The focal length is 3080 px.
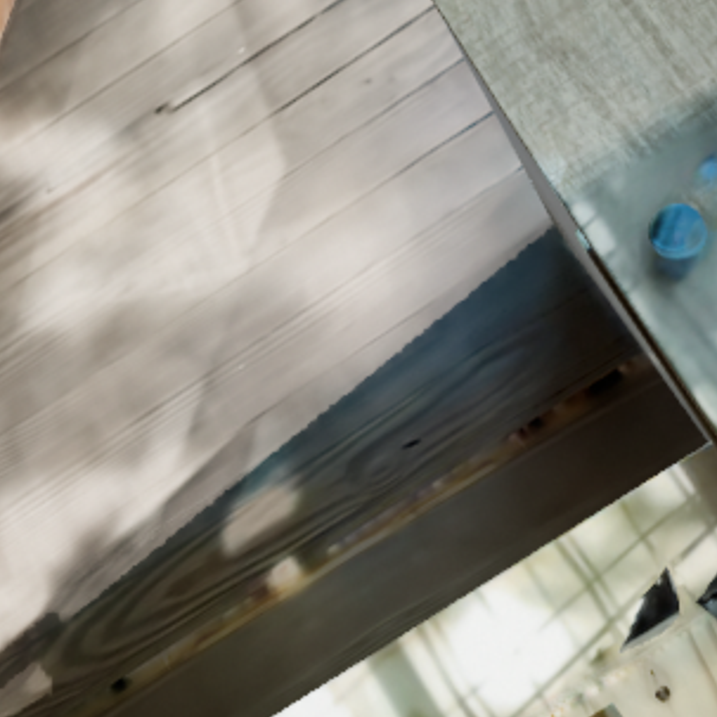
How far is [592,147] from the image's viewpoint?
1.767m

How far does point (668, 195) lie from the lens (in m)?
1.740

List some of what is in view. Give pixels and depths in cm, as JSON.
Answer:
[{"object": "black triangular scrap", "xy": [661, 595], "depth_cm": 169.0}, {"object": "blue bottle cap", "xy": [680, 221], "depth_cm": 171.7}]

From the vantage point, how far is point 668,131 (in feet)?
5.762

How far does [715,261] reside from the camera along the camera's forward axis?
1715 mm

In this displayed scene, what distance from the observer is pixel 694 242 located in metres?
1.711

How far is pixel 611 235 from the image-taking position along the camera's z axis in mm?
1741
